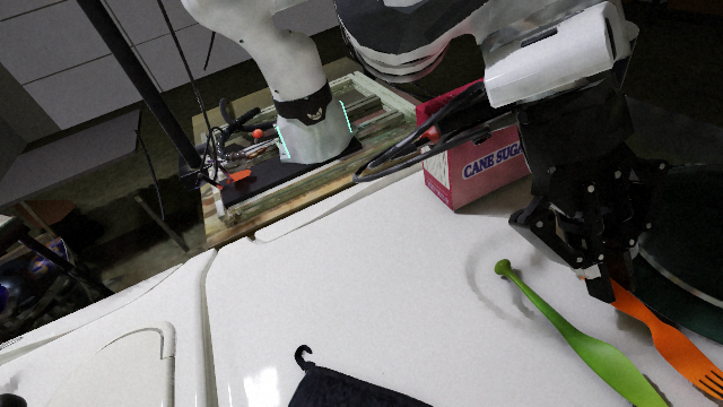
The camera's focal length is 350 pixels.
Is the surface at 321,372 at less than 500 mm from the camera? Write 1 for yes and 0 for no.
1
closer one? the surface at 105,353 / the surface at 377,48
the surface at 377,48
Calculate the distance from the surface at 321,372 to the surface at 421,375.
roughly 92 mm
